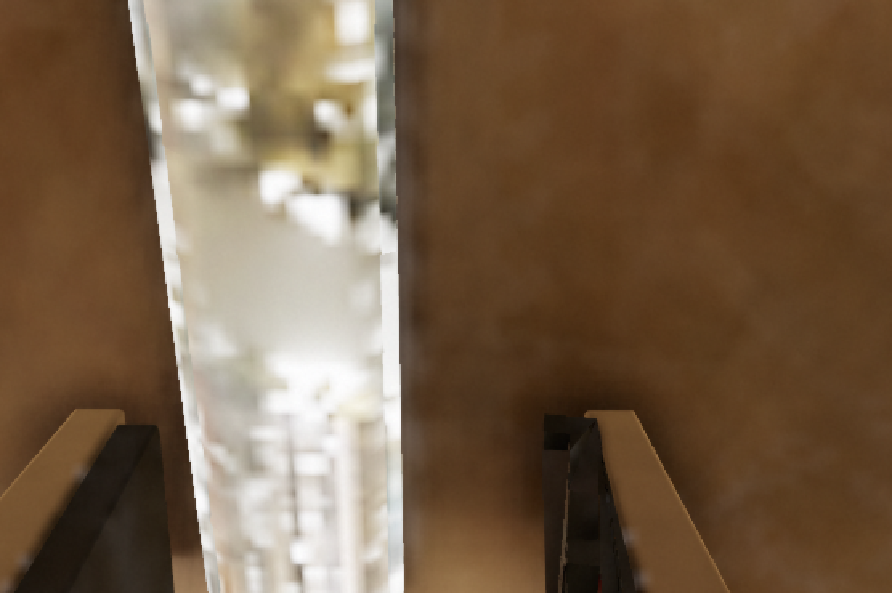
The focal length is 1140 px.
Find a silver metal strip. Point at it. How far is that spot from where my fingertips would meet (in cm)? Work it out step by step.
Where the fingertips would meet: pixel (356, 528), depth: about 9.2 cm
Silver metal strip: pixel (315, 254), depth: about 8.4 cm
Forward = object depth - fingertip depth = 8.4 - 9.2 = -0.8 cm
Right of the fingertips: about -0.3 cm
Down from the fingertips: about -2.2 cm
Total distance = sqrt(forward^2 + right^2 + down^2) = sqrt((-0.8)^2 + (-0.3)^2 + (-2.2)^2) = 2.4 cm
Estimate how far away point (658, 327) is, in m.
0.092
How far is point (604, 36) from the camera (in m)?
0.080
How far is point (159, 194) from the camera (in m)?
0.083
